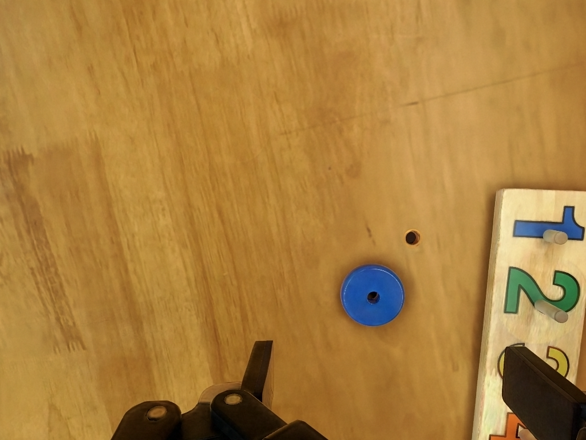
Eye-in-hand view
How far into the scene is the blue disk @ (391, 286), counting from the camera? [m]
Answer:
0.238 m
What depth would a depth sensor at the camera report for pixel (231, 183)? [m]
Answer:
0.248 m
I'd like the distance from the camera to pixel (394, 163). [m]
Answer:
0.241 m
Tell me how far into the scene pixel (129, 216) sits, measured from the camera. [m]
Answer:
0.253 m
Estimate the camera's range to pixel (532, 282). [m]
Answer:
0.233 m
